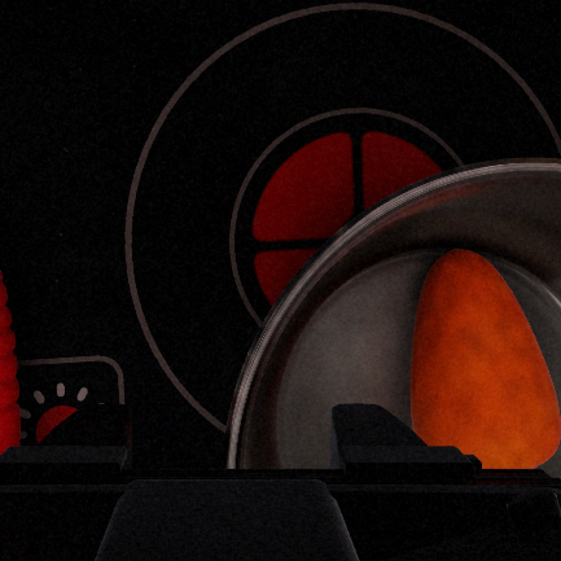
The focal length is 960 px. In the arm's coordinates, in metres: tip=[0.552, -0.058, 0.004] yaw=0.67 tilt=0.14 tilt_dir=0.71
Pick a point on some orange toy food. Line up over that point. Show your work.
Orange toy food: at (486, 411)
Where the gripper would land: (207, 425)
Gap right in the picture ≈ 0.054 m
Gap up in the picture ≈ 0.009 m
Picture right, in the arm's axes = (cos(yaw), sin(yaw)) = (cos(0.67), sin(0.67)) = (0.784, 0.621)
Picture up, in the arm's axes = (-sin(yaw), cos(yaw)) = (-0.621, 0.784)
Move = gap right * picture right + gap up * picture up = 0.054 * (0.784, 0.621) + 0.009 * (-0.621, 0.784) = (0.037, 0.041) m
Goal = tip + move = (0.552, -0.058) + (0.037, 0.041) = (0.589, -0.017) m
Distance to move = sqrt(0.037^2 + 0.041^2) = 0.055 m
Lined up before moving (within 0.02 m)? 0.055 >= 0.02, so no
